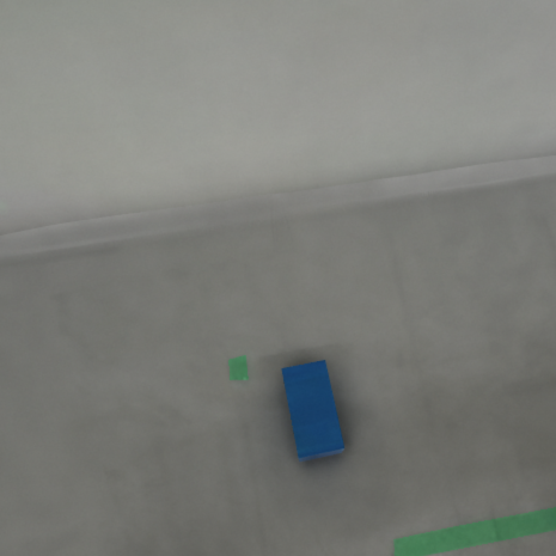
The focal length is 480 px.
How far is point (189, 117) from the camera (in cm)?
39.5
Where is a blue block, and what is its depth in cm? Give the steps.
Pixel: (322, 413)
Edge pixels: (303, 364), (322, 456)
Apparent size = sqrt((322 - 303)^2 + (456 - 364)^2) = 94 px
Real size: about 8.2 cm
Distance = focal length * real size / apparent size = 480 * 8.2 / 94 = 41.9 cm
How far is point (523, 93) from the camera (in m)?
0.45
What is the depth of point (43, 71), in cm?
33.2
